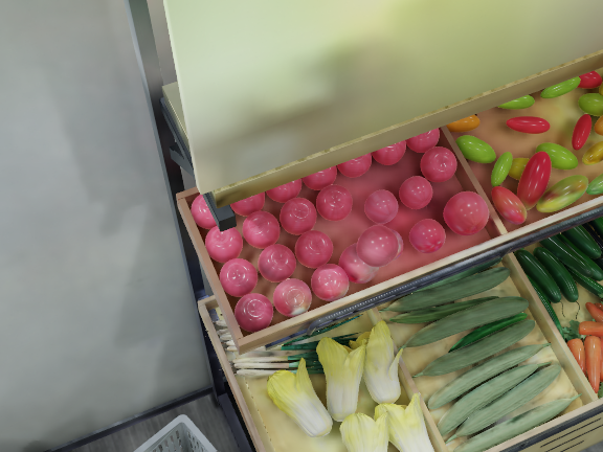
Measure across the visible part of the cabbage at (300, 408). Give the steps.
Physical span ≈ 17.2 cm
Edges: (283, 370), (313, 437)
Span in the image = sqrt((313 - 283)^2 + (437 - 370)^2) = 73 px
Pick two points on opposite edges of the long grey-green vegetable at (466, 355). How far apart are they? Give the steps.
Physical span ≈ 32.1 cm
Edges: (423, 375), (535, 324)
Span in the image = sqrt((535 - 423)^2 + (375 - 324)^2) = 123 px
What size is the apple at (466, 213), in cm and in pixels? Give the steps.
Physical span ≈ 9.0 cm
Edges: (451, 229), (482, 197)
Span in the image = sqrt((482 - 451)^2 + (229 - 197)^2) = 45 px
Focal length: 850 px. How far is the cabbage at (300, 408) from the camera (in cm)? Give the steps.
Distance from the camera = focal length * physical span / span in the image = 850 * 17.2 / 73 = 200.3 cm
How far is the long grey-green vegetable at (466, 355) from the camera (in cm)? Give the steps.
Distance from the camera = focal length * physical span / span in the image = 850 * 32.1 / 123 = 221.8 cm
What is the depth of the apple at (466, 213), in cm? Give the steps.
Distance from the camera = focal length * physical span / span in the image = 850 * 9.0 / 45 = 170.0 cm
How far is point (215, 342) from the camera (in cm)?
205.6
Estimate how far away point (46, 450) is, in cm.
262.9
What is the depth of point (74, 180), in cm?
173.1
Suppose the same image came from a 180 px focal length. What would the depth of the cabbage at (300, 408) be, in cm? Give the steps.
Distance from the camera = focal length * physical span / span in the image = 180 * 17.2 / 73 = 42.4 cm
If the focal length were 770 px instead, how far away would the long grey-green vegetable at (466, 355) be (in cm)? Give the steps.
Distance from the camera = focal length * physical span / span in the image = 770 * 32.1 / 123 = 201.0 cm
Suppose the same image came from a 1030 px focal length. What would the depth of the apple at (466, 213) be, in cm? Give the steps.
Distance from the camera = focal length * physical span / span in the image = 1030 * 9.0 / 45 = 206.0 cm
